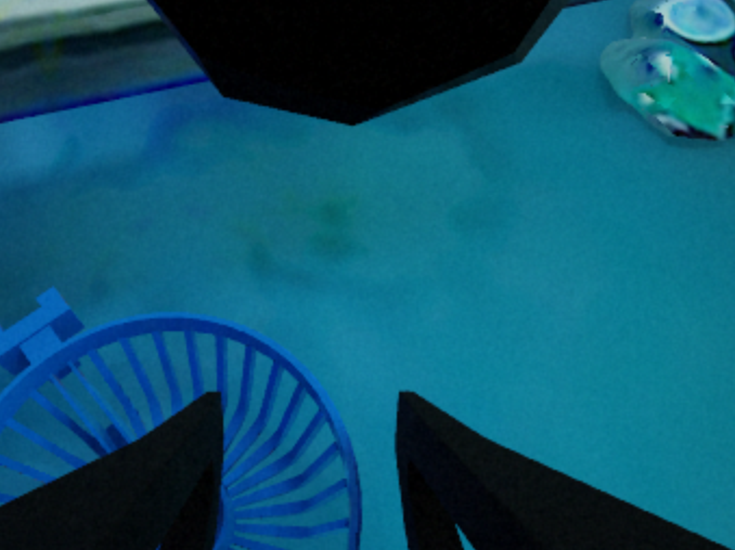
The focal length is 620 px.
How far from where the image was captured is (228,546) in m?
0.15

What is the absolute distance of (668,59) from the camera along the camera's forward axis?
21.2cm

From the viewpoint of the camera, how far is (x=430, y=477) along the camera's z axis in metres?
0.10

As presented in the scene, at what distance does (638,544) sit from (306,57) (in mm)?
59

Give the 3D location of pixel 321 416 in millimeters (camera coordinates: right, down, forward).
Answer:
(-11, 32, 139)

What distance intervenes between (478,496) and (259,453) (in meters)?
0.09

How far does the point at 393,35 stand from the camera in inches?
0.80

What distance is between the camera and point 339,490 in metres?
0.13

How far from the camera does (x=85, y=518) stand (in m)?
0.06

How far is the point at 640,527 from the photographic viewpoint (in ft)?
0.21

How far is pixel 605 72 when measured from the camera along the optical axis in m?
0.23

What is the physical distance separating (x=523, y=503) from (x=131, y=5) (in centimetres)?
23.7

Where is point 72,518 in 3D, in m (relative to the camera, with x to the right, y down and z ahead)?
(-0.030, 0.025, 0.061)
